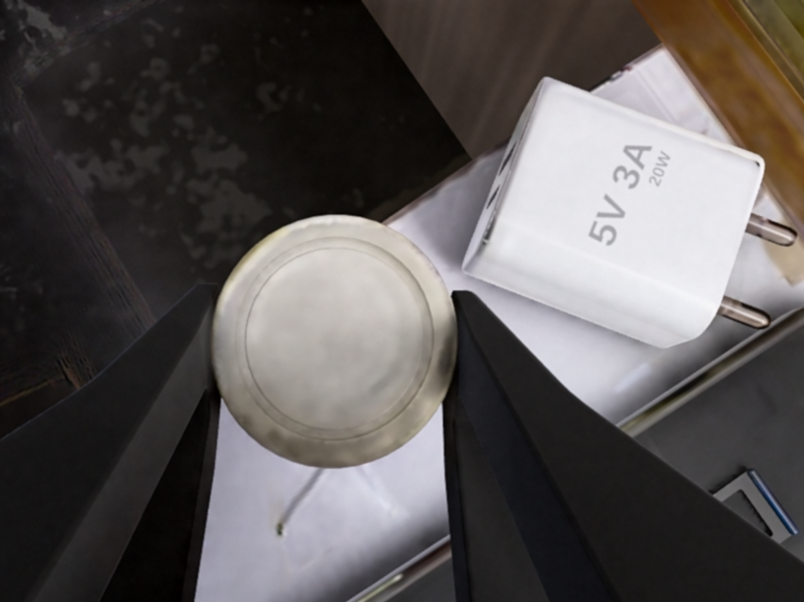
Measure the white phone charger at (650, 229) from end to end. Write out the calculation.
Real size ≈ 4.8 cm
Edge pixels: (497, 171), (734, 261)
Apparent size = √((734 - 497)² + (261 - 171)²) = 254 px
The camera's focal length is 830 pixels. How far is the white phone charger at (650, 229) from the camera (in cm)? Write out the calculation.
Depth = focal length × real size / apparent size = 830 × 4.8 / 254 = 15.7 cm
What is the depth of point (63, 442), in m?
0.069
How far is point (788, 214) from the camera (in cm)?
18.9
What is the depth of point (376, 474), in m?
0.178
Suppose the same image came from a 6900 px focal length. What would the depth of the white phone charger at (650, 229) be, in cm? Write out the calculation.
Depth = focal length × real size / apparent size = 6900 × 4.8 / 254 = 130.4 cm
